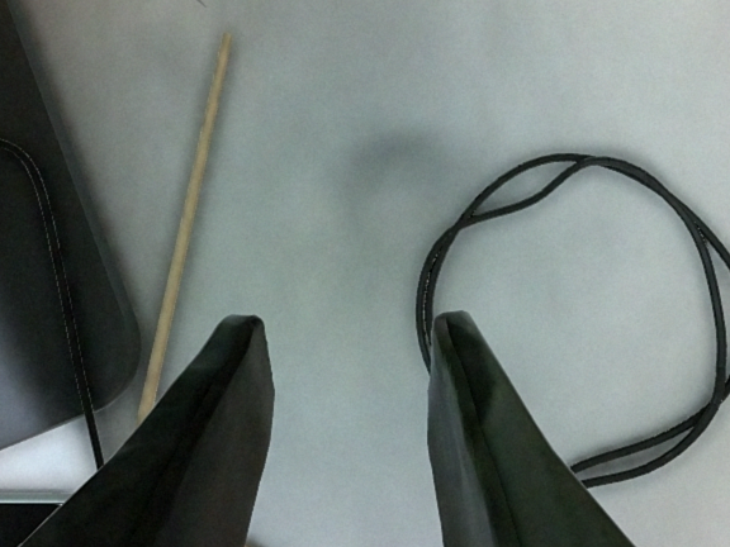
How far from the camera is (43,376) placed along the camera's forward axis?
0.737 feet

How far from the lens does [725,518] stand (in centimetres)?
20.6

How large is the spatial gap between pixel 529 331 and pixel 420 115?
0.11 metres

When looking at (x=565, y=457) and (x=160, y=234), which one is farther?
(x=160, y=234)

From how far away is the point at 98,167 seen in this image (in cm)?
23.8

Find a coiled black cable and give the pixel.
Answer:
[584,160]

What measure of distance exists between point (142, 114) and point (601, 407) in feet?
0.80

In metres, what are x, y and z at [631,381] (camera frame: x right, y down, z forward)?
(0.113, 0.046, 0.211)

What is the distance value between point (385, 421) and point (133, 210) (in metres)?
0.15

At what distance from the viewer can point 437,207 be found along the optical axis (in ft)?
0.72

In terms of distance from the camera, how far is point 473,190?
22.0 centimetres

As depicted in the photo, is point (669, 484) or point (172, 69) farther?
point (172, 69)

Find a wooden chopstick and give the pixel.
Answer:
(202,146)

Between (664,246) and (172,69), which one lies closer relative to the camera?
(664,246)

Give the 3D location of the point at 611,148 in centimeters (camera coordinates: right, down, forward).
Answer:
(10.6, -5.4, 21.4)

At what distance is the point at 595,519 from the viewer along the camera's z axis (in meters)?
0.05

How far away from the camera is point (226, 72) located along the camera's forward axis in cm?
23.2

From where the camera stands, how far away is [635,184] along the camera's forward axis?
0.21 meters

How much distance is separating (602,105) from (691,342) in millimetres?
107
